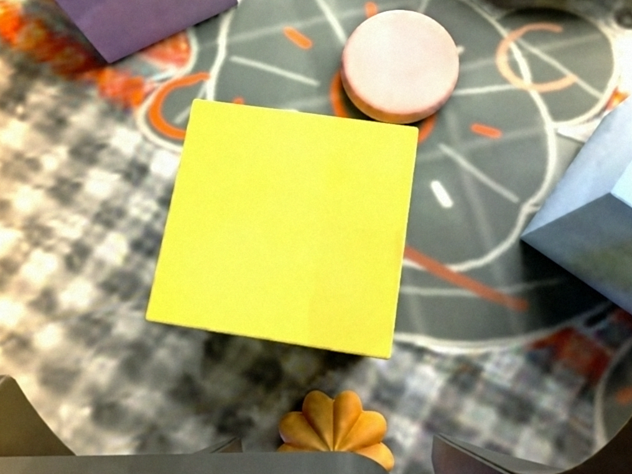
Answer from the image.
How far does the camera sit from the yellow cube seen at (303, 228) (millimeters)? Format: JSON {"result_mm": 120}
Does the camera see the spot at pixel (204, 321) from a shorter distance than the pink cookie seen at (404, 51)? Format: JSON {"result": true}
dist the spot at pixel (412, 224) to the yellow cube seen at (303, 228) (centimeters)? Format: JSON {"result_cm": 6.9}
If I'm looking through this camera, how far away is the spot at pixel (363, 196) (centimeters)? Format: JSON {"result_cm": 12.1}
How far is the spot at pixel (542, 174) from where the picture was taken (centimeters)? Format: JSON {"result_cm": 18.1}
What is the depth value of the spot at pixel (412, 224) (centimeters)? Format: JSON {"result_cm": 17.8}
